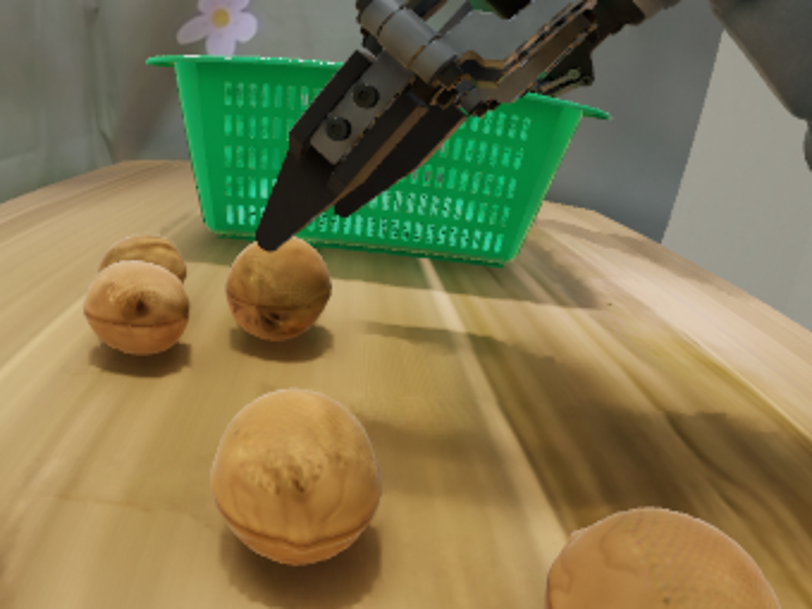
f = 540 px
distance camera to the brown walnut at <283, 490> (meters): 0.08
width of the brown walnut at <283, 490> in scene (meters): 0.03
